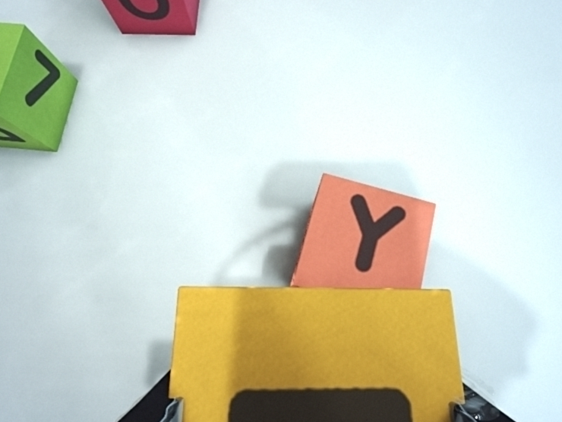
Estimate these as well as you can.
The red letter block at (x=134, y=4) is on the left or the right of the end effector? left
How far to go forward till I'm level with the red letter block at (x=134, y=4)? Use mm. 169 millimeters
